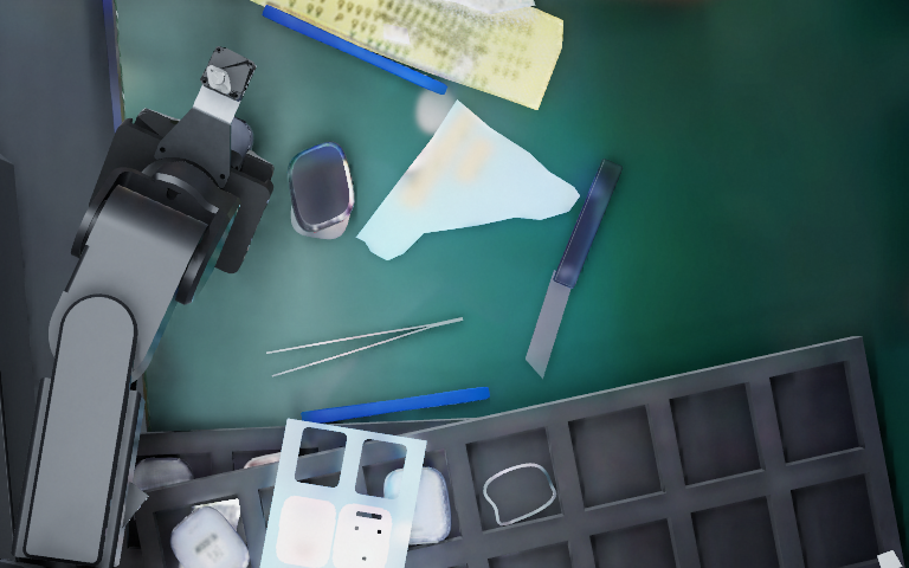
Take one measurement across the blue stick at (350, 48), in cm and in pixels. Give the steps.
Physical size ~ 13.6 cm
Endpoints: (263, 10), (446, 90)
Size in the image = sqrt((446 - 263)**2 + (90 - 10)**2) = 200 px
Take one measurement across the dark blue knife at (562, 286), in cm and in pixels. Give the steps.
Physical size ~ 15.2 cm
Endpoints: (532, 366), (610, 161)
Size in the image = sqrt((610 - 532)**2 + (366 - 161)**2) = 219 px
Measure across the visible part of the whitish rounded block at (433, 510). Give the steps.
Physical size ~ 4.7 cm
Endpoints: (428, 543), (440, 473)
Size in the image = sqrt((440 - 428)**2 + (543 - 473)**2) = 71 px
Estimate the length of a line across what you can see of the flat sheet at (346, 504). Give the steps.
Physical size ~ 9.4 cm
Endpoints: (273, 491), (412, 516)
Size in the image = sqrt((412 - 273)**2 + (516 - 491)**2) = 141 px
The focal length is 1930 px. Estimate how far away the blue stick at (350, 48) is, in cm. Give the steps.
Depth = focal length * physical size / size in the image = 1930 * 13.6 / 200 = 131.2 cm
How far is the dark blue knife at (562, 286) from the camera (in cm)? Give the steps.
Depth = focal length * physical size / size in the image = 1930 * 15.2 / 219 = 134.0 cm
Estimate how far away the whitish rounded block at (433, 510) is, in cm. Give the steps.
Depth = focal length * physical size / size in the image = 1930 * 4.7 / 71 = 127.8 cm
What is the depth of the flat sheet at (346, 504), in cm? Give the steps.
Depth = focal length * physical size / size in the image = 1930 * 9.4 / 141 = 128.7 cm
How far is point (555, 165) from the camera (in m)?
1.335
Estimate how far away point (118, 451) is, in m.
1.075
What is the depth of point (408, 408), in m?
1.321
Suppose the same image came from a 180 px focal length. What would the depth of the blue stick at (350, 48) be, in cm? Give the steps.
Depth = focal length * physical size / size in the image = 180 * 13.6 / 200 = 12.2 cm
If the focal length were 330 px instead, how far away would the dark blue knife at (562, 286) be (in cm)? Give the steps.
Depth = focal length * physical size / size in the image = 330 * 15.2 / 219 = 22.9 cm
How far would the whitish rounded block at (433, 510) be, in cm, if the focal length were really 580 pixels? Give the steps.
Depth = focal length * physical size / size in the image = 580 * 4.7 / 71 = 38.4 cm
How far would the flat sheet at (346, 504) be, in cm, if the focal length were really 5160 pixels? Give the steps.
Depth = focal length * physical size / size in the image = 5160 * 9.4 / 141 = 344.0 cm
